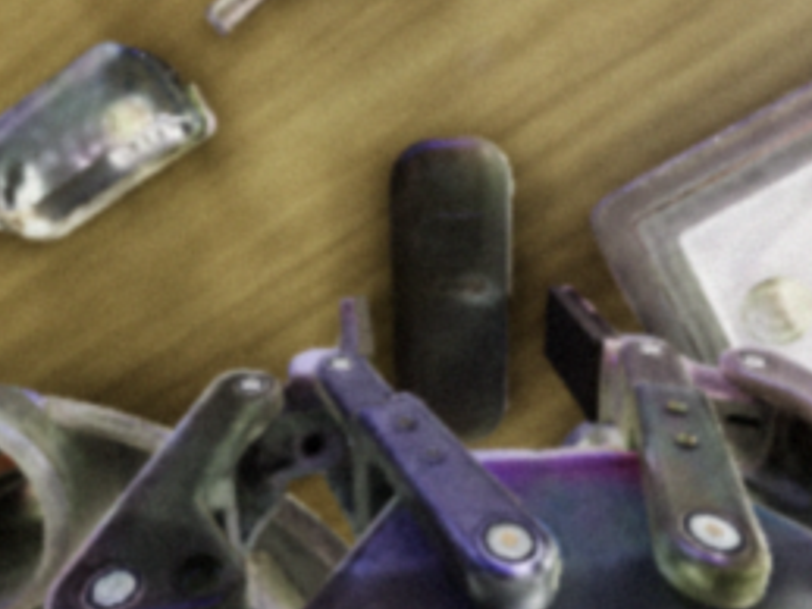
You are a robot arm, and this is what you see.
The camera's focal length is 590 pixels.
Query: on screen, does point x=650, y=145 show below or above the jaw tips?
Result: above
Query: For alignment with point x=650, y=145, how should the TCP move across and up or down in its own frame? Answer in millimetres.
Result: 58 millimetres right, 49 millimetres up
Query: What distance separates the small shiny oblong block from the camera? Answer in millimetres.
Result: 159 millimetres
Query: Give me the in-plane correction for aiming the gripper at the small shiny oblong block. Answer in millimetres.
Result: 91 millimetres left, 60 millimetres up
